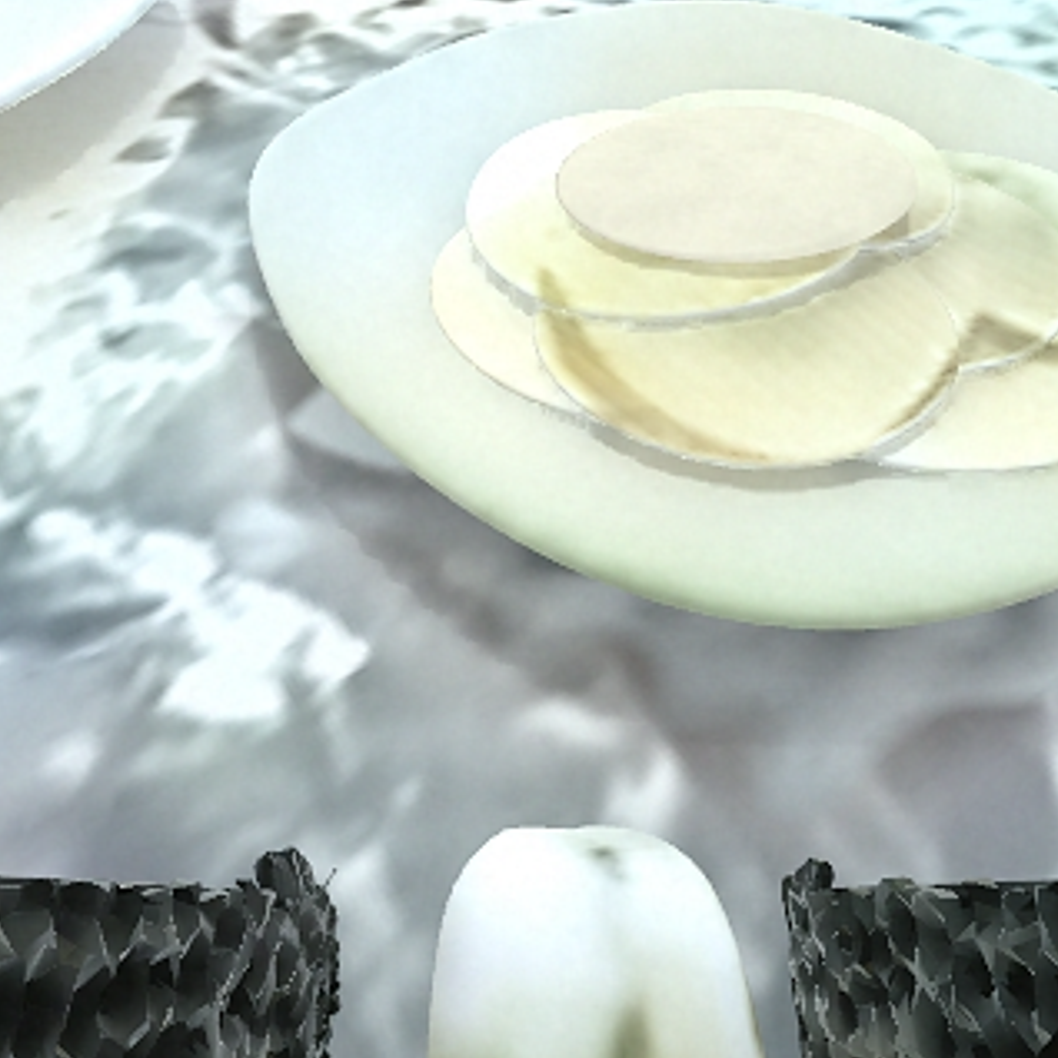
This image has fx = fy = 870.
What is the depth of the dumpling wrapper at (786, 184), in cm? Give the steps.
Real size ~ 7.2 cm
Opposite edges: (556, 184), (917, 184)
Size in the image = 917 - 556 = 361 px
Distance = focal length * real size / size in the image = 870 * 7.2 / 361 = 17.4 cm
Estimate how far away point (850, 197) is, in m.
0.169
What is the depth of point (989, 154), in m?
0.202
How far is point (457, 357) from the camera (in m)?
0.155
